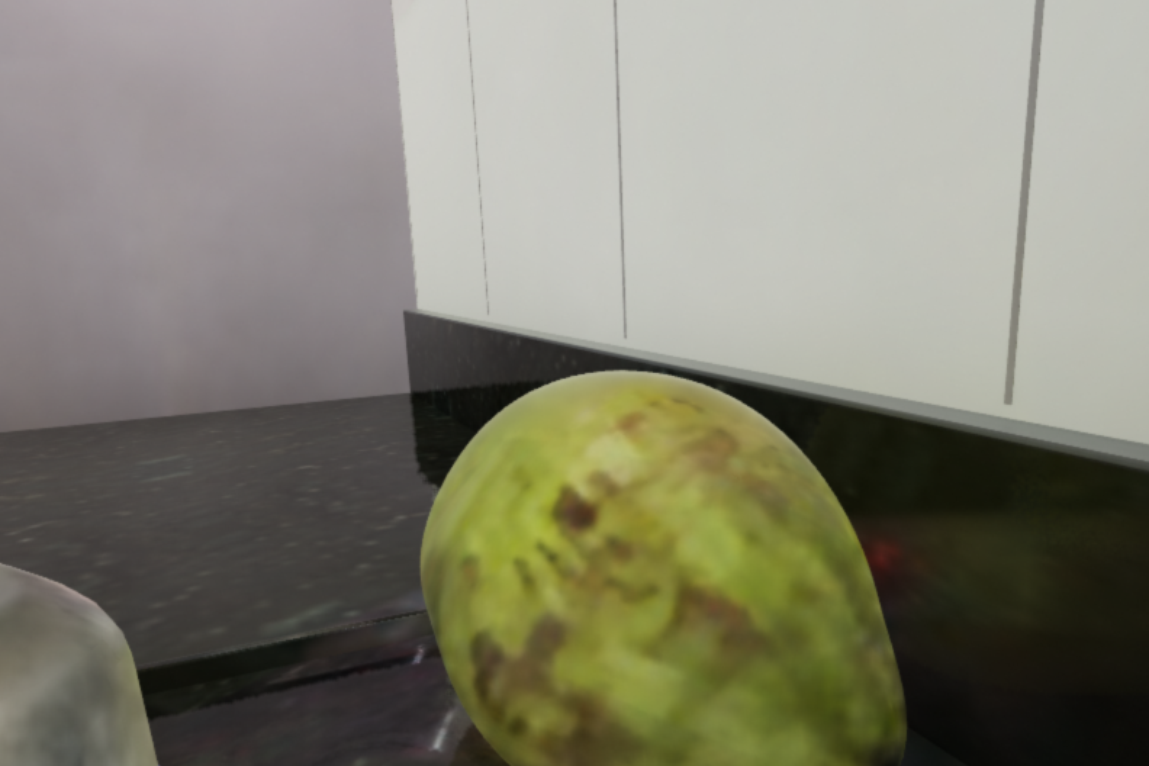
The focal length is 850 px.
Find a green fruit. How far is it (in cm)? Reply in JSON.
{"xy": [742, 643], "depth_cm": 24.1}
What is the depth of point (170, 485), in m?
0.719
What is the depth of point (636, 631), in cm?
25.6
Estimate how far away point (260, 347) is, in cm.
107.8
